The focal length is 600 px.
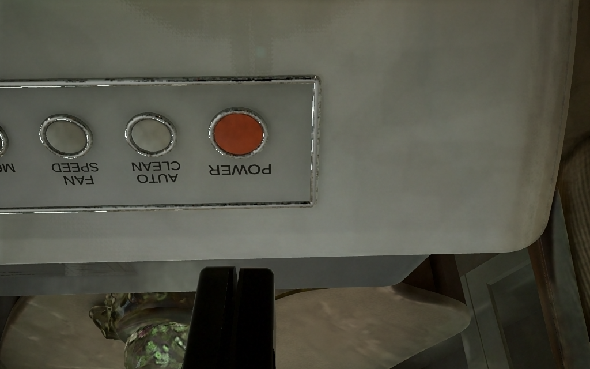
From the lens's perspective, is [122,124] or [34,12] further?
[122,124]

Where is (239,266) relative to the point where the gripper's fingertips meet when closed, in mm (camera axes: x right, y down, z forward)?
(-15, 14, 154)

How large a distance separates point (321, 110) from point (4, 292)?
0.237m

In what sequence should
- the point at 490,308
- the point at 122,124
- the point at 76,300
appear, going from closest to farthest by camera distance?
the point at 122,124, the point at 76,300, the point at 490,308

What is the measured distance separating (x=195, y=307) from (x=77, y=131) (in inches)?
3.34

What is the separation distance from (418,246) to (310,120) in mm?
67

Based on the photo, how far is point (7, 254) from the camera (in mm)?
213

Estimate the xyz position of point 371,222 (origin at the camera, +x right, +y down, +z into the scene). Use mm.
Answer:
(26, 13, 210)

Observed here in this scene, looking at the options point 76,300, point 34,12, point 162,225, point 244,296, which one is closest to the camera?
point 244,296

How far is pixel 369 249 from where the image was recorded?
0.217 m

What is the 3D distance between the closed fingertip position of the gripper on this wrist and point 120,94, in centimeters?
7.4

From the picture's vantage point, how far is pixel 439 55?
17.1 centimetres

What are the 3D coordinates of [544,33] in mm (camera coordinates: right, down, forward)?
(70, -42, 168)

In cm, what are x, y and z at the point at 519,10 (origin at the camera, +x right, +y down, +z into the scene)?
(6.1, -4.7, 16.4)

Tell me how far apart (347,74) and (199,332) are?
3.53 inches

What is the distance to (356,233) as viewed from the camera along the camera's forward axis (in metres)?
0.213

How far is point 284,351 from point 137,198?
0.733m

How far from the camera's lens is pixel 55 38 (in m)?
0.164

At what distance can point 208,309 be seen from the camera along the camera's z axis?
0.121 meters

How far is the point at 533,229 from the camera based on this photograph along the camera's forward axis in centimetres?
21.8

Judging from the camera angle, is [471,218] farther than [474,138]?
Yes

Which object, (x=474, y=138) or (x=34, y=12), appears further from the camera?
(x=474, y=138)

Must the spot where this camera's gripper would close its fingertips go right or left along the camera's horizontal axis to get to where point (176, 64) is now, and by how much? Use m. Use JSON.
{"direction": "left", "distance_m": 0.021}

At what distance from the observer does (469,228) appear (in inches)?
8.38

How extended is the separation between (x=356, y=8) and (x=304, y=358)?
31.81 inches

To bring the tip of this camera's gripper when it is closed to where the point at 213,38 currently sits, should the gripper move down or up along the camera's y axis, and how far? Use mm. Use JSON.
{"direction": "up", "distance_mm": 65}

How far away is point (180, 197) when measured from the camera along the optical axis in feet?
0.654
